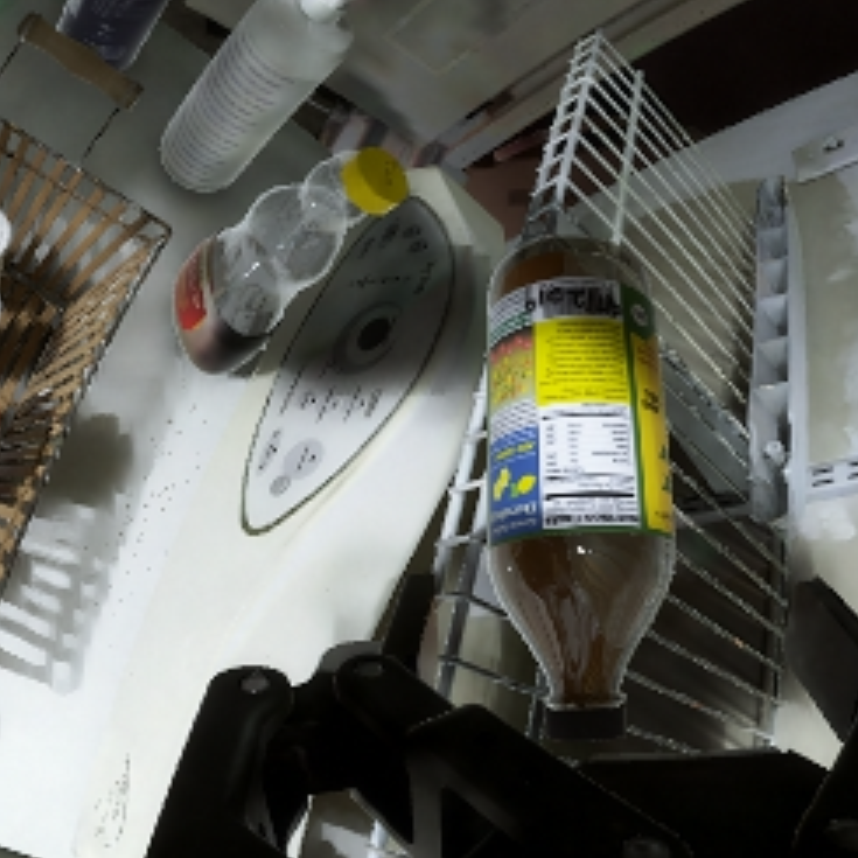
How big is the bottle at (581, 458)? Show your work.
Real size ≈ 17.5 cm
Edges: (581, 235), (581, 710)
Size in pixels = 710 - 235 = 475 px
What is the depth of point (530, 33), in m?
1.419
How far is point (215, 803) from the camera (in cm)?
7.7
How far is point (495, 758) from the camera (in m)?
0.085
